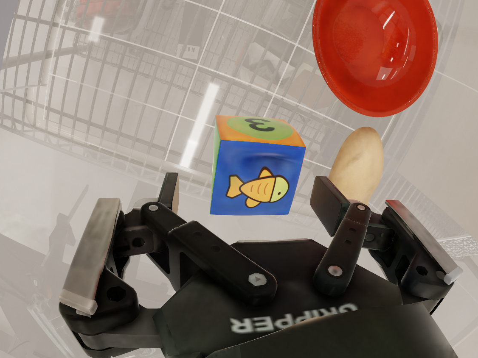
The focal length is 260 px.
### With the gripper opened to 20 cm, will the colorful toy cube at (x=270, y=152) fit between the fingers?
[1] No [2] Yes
2

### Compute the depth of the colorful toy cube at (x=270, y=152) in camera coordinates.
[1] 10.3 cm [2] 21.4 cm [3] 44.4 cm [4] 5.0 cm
2

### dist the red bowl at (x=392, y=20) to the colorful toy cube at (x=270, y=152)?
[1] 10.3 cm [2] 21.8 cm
2

